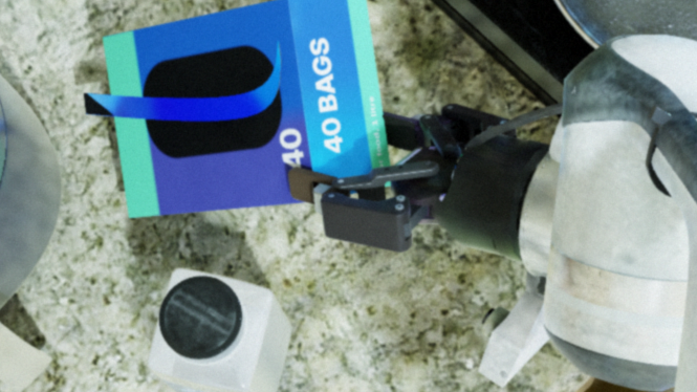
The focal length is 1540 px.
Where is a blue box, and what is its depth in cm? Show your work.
Position in the image: (267, 62)
Edges: (219, 11), (248, 207)
Apparent size = √((248 - 219)² + (207 - 11)²) = 198 px
Physical size ≈ 13.5 cm
Distance from the camera = focal length × physical size / apparent size = 1540 × 13.5 / 198 = 105.0 cm
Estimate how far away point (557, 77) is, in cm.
113.8
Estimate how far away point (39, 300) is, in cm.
118.5
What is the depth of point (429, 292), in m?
1.153
